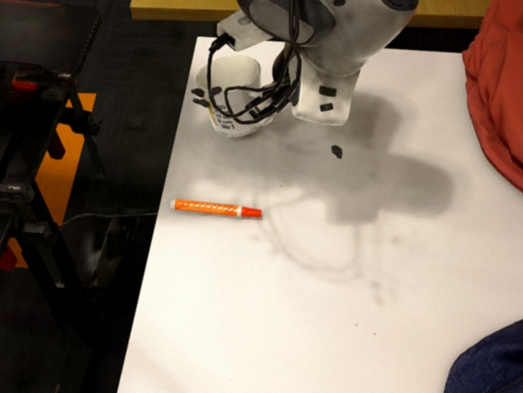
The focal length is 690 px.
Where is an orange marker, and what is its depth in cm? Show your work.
Position in the image: (191, 204)
Edge pixels: (170, 203), (241, 211)
Size in the image = sqrt((241 - 170)^2 + (211 - 203)^2) = 71 px
True size ≈ 10.3 cm
Depth = focal length * true size / size in the image = 690 * 10.3 / 71 = 100.1 cm
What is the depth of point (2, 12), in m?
1.15
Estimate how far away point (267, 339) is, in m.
0.88
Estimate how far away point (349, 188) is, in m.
1.01
